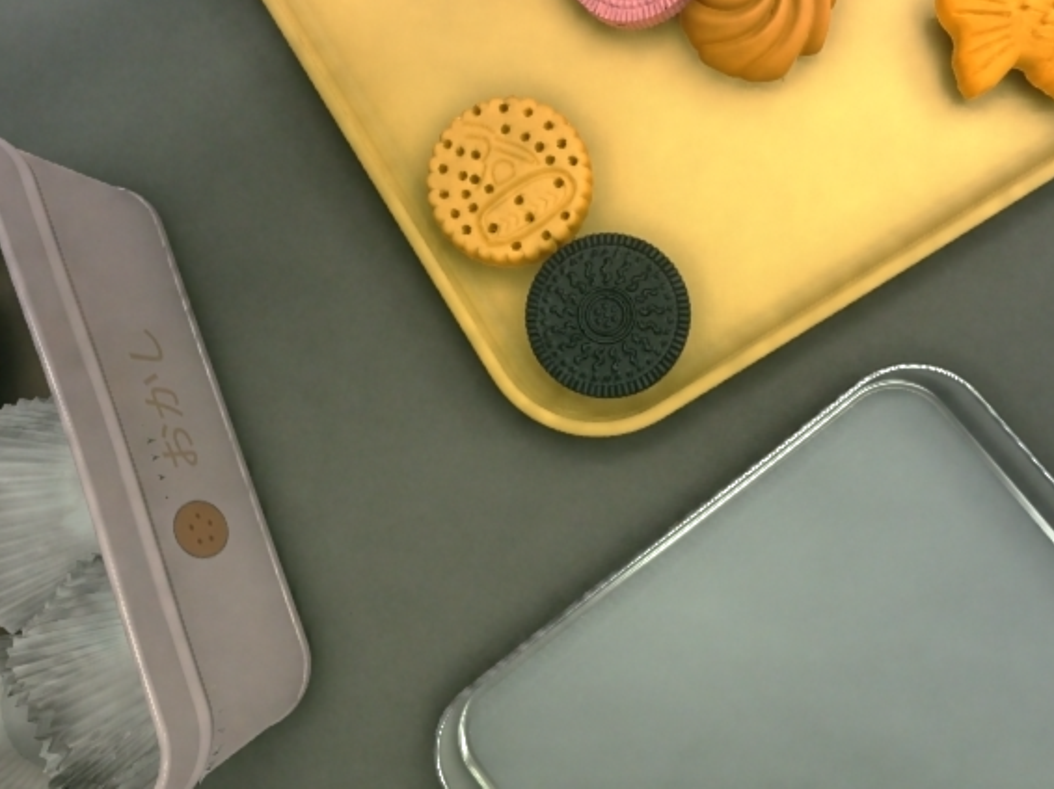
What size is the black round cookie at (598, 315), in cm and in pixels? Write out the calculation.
Actual size: about 4.6 cm
Opposite edges: (525, 315), (690, 315)
Size in the image = 690 - 525 = 165 px
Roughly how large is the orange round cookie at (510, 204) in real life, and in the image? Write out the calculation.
Actual size: about 4.9 cm
Opposite edges: (510, 96), (510, 267)
Size in the image = 267 - 96 = 171 px
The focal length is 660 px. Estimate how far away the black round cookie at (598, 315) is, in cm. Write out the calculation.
Distance = focal length * actual size / size in the image = 660 * 4.6 / 165 = 18.4 cm
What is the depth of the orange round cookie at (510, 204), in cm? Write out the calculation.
Distance = focal length * actual size / size in the image = 660 * 4.9 / 171 = 18.9 cm
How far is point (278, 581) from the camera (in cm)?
20.3
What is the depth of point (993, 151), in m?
0.184
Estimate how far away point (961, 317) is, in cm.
18.8
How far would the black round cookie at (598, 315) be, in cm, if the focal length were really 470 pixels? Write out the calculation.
Distance = focal length * actual size / size in the image = 470 * 4.6 / 165 = 13.1 cm
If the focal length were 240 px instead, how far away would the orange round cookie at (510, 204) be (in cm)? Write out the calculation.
Distance = focal length * actual size / size in the image = 240 * 4.9 / 171 = 6.9 cm
